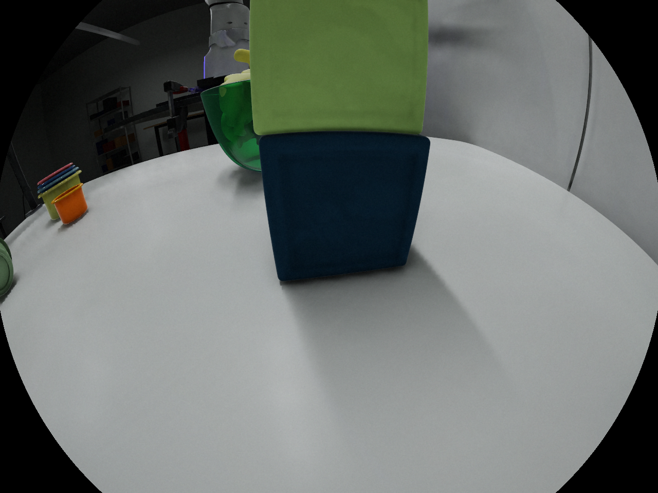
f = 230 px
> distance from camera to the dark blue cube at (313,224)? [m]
0.077 m.
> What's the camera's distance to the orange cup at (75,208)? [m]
0.143 m.
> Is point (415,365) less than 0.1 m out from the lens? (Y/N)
Y.
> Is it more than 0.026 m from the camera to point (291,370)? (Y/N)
Y.
